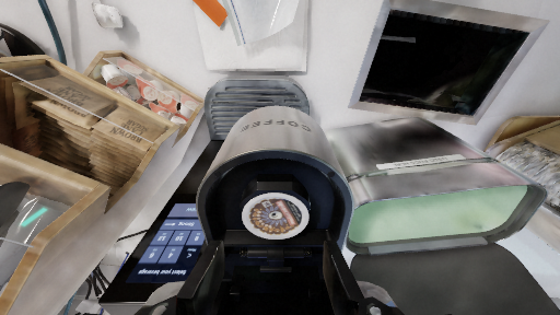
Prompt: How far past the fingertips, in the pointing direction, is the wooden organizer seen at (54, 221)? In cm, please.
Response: approx. 1.6 centimetres

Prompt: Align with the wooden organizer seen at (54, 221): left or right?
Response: left

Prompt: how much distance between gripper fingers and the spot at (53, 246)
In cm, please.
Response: approx. 14.8 centimetres

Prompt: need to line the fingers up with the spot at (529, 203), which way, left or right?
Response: right

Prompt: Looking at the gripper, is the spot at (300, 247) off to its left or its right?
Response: right

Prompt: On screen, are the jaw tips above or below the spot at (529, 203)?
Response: below

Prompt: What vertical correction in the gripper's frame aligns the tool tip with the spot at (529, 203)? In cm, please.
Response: down: 2.7 centimetres

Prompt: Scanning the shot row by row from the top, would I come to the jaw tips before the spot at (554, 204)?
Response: no

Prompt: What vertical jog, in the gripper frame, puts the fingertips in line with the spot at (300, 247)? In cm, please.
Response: down: 3.4 centimetres

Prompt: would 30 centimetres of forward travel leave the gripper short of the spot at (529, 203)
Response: no

